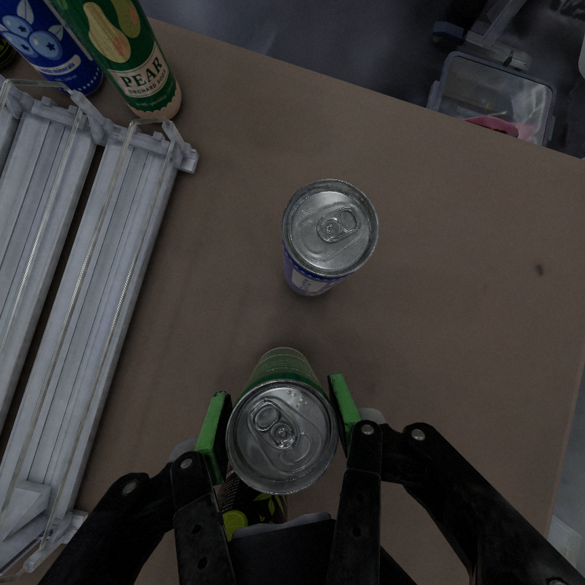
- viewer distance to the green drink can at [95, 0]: 7.0 in
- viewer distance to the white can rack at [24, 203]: 10.2 in
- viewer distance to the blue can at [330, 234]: 5.4 in
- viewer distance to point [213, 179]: 10.7 in
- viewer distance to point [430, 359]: 10.1 in
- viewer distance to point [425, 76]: 50.2 in
